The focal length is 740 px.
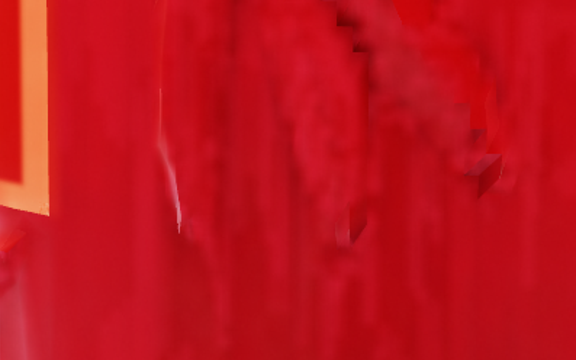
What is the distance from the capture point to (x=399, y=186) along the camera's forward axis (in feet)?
0.11

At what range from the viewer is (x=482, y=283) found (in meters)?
0.04

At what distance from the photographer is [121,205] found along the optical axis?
3.8cm

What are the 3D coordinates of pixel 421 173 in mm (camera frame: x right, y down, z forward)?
(6, 0, 34)

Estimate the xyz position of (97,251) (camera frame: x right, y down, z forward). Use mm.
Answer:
(-10, 4, 39)

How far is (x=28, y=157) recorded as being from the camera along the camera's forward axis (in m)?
0.04

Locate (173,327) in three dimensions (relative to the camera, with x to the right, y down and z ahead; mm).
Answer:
(-6, 8, 38)

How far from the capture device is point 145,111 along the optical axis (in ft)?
0.12

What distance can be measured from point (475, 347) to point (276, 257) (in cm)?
1.0

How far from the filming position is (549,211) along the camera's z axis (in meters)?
0.03

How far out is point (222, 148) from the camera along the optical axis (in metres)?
0.04

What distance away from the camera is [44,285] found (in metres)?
0.04

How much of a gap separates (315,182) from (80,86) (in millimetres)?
14

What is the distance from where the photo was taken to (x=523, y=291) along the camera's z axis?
35 millimetres

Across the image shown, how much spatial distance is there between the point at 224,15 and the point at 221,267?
0.040 ft
